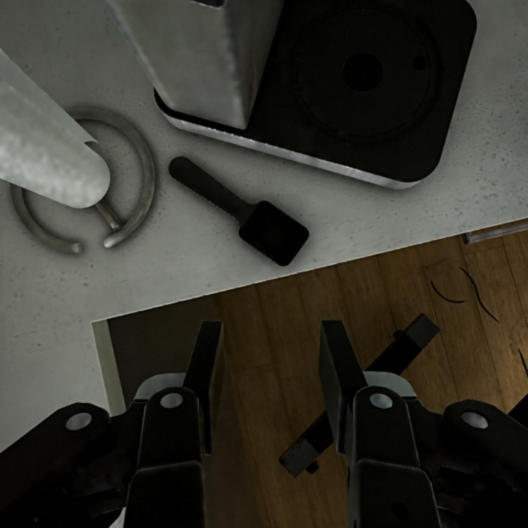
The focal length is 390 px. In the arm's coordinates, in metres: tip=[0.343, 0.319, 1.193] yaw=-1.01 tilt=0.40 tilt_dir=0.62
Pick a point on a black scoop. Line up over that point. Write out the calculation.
Black scoop: pixel (280, 241)
Spot straight below the gripper: (273, 289)
Offset right in the picture ~ 0.006 m
Offset up in the picture ~ 0.061 m
Picture right, in the arm's axes = (cos(yaw), sin(yaw)) = (cos(-1.01), sin(-1.01)) = (0.532, -0.847)
Picture up, in the arm's axes = (-sin(yaw), cos(yaw)) = (0.847, 0.532)
Move = offset right * picture right + offset up * picture up = 0.006 * (0.532, -0.847) + 0.061 * (0.847, 0.532) = (0.055, 0.027) m
New position = tip + move = (0.343, 0.319) + (0.055, 0.027) = (0.398, 0.346) m
Distance to move = sqrt(0.055**2 + 0.027**2) = 0.061 m
Already lined up (within 0.02 m)? 0.061 >= 0.02, so no
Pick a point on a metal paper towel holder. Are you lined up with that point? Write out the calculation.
Metal paper towel holder: pixel (112, 240)
Spot straight below the gripper: (273, 289)
Offset right in the picture ~ -0.153 m
Offset up in the picture ~ 0.061 m
Picture right, in the arm's axes = (cos(yaw), sin(yaw)) = (cos(-1.01), sin(-1.01)) = (0.532, -0.847)
Picture up, in the arm's axes = (-sin(yaw), cos(yaw)) = (0.847, 0.532)
Move = offset right * picture right + offset up * picture up = -0.153 * (0.532, -0.847) + 0.061 * (0.847, 0.532) = (-0.030, 0.162) m
New position = tip + move = (0.343, 0.319) + (-0.030, 0.162) = (0.313, 0.481) m
Distance to move = sqrt((-0.030)**2 + 0.162**2) = 0.165 m
Lined up (within 0.02 m)? 0.165 >= 0.02, so no
